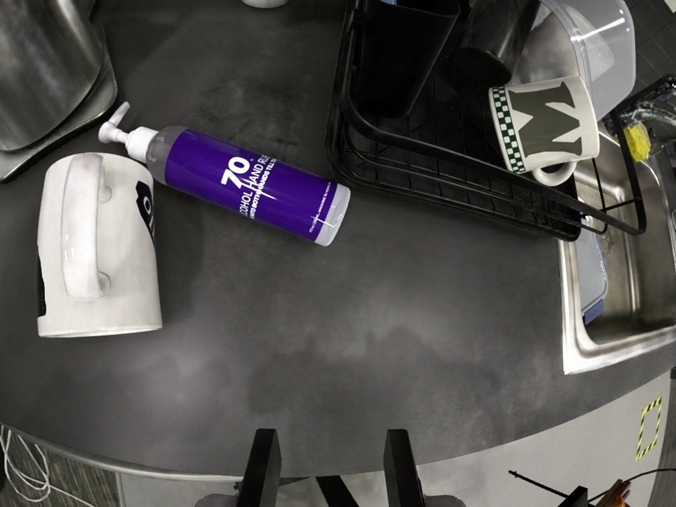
For this image, determine the depth of the dark cup at 489,53. Round it. Answer: 23 cm
Tell me the distance from the camera to the purple bottle at 320,220. Round it. Answer: 22 cm
If you measured from the camera, how much farther would the spot at 514,59 be than the black dish rack at 348,109? Round it. Answer: 9 cm
Is it the case that the white mug at 74,280 lies farther from the camera than the cutlery holder at 390,51? (yes/no) Answer: No
If I drew a straight line from the white mug at 74,280 to the purple bottle at 320,220, how long would it be? Round it. Answer: 15 cm
How much distance separates the camera from the spot at 654,147? Round it. Answer: 48 cm
Is the spot at 486,127 more than 13 cm from where the picture was taken? (yes/no) Answer: Yes
Which sits in front relative to the camera, the spot at 672,255 or the spot at 52,364? Answer: The spot at 52,364
